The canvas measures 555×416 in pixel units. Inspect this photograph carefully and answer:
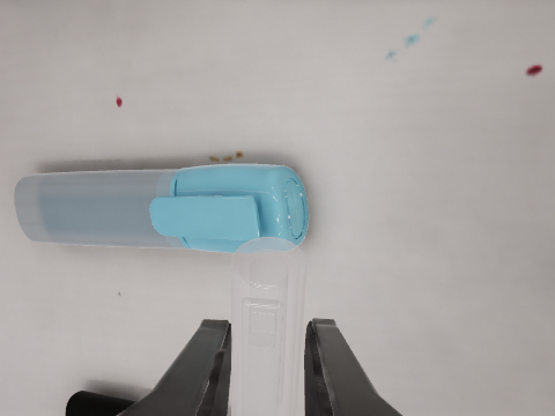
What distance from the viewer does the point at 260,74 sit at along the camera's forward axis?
0.793 ft

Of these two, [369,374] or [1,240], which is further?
[1,240]

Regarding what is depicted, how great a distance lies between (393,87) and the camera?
21.7 cm

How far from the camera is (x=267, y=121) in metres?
0.245

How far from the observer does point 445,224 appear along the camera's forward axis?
0.219 m

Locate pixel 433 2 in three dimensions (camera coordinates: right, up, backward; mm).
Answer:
(37, 49, -205)

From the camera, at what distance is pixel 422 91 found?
0.698 ft

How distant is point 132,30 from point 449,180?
0.112 metres

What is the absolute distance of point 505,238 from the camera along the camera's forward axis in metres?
0.210

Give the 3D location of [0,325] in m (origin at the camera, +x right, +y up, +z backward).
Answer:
(-0.113, -0.048, -0.358)

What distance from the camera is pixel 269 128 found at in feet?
0.804

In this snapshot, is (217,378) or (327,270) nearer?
(217,378)

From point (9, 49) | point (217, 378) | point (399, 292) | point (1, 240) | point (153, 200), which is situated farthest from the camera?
point (1, 240)

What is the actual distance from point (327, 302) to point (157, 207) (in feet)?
0.187

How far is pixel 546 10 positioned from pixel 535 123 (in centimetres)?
2.5

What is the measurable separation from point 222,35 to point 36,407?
19.1cm

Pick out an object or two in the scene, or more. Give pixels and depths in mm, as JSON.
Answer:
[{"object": "light blue pen cap", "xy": [253, 199], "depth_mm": 231}, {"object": "light blue highlighter", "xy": [64, 216], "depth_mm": 287}]

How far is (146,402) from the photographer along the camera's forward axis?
103 millimetres
